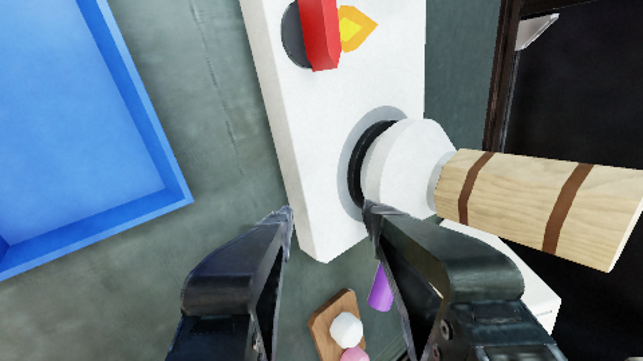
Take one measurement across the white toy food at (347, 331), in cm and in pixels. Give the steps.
Actual size ≈ 3.1 cm
Opposite edges: (334, 318), (358, 342)
Size in pixels = sqrt((358 - 334)^2 + (342 - 318)^2) = 34 px
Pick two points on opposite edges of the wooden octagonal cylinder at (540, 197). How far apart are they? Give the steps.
Actual size ≈ 4.2 cm
Opposite edges: (525, 245), (554, 159)
Size in pixels = sqrt((554 - 525)^2 + (245 - 159)^2) = 91 px
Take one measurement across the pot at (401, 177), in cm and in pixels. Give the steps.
Actual size ≈ 4.8 cm
Opposite edges: (367, 149), (440, 174)
Size in pixels = sqrt((440 - 367)^2 + (174 - 149)^2) = 77 px
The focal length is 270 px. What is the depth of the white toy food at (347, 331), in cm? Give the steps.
Distance from the camera = focal length * actual size / size in pixels = 270 * 3.1 / 34 = 24.6 cm
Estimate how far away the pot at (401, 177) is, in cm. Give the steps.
Distance from the camera = focal length * actual size / size in pixels = 270 * 4.8 / 77 = 16.8 cm
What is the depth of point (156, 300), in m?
0.163
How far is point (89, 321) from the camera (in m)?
0.145
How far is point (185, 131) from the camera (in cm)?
14.6
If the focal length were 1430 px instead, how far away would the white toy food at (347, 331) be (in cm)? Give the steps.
Distance from the camera = focal length * actual size / size in pixels = 1430 * 3.1 / 34 = 130.4 cm
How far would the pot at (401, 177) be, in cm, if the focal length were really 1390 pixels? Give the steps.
Distance from the camera = focal length * actual size / size in pixels = 1390 * 4.8 / 77 = 86.6 cm
